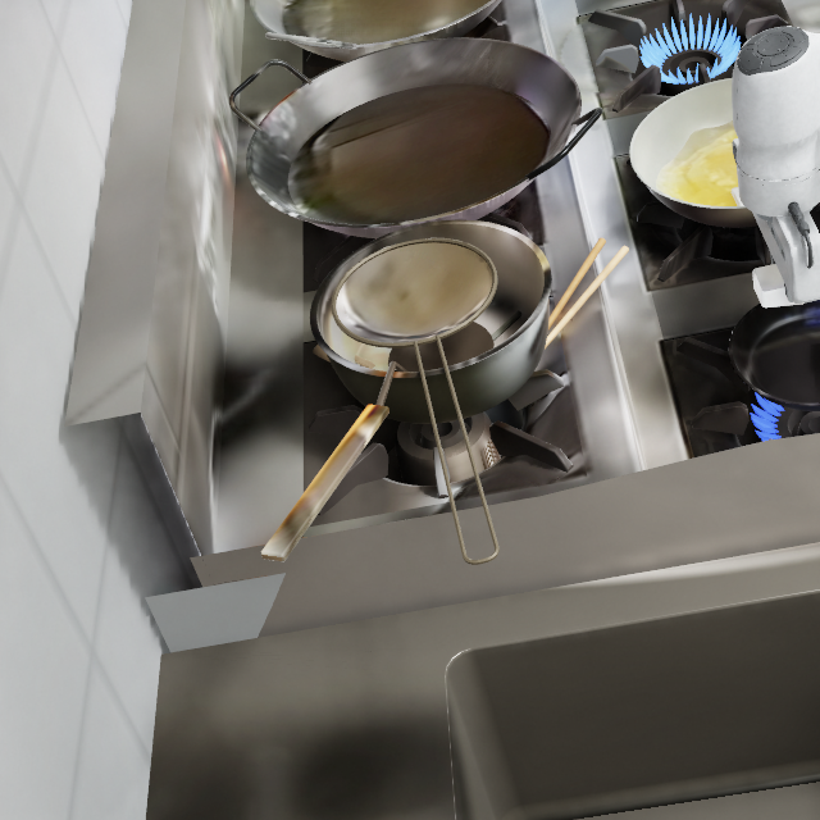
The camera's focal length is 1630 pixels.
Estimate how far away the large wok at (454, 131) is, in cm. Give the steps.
True size ≈ 45.2 cm
Edges: (246, 158), (601, 113)
Size in pixels = √((601 - 246)² + (158 - 113)²) = 358 px
Depth = focal length × true size / size in pixels = 1630 × 45.2 / 358 = 205.8 cm
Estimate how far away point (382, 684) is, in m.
1.630
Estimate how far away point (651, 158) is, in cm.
213.2
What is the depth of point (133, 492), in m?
1.732
